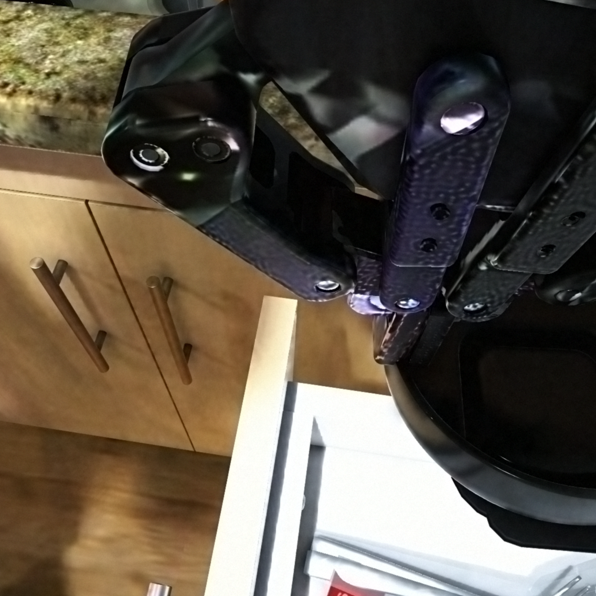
Q1. Okay, the spot at <369, 112> versus the spot at <216, 364>: which one's closer to the camera?
A1. the spot at <369, 112>

Q2. Which one is more in the foreground, the spot at <268, 350> or the spot at <225, 156>?
A2. the spot at <225, 156>

Q3. Please report the distance between the lens and the spot at <358, 400>.
A3. 297 mm

Q4. Can you tell how far the spot at <87, 501> is from the camera?
A4. 1006 mm

Q5. Report the point-to-point distance between the spot at <268, 350> and the spot at <87, 501>.
A5. 878 mm

Q6. What's the distance from my viewpoint to the spot at <193, 158>?
A6. 86 mm

